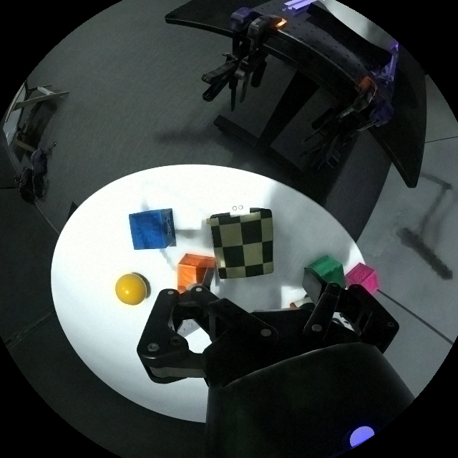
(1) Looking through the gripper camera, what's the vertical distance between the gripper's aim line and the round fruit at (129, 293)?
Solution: Down by 7.9 cm.
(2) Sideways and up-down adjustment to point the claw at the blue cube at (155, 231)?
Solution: Left by 13.4 cm, up by 2.5 cm.
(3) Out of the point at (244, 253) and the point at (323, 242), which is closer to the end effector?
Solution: The point at (244, 253).
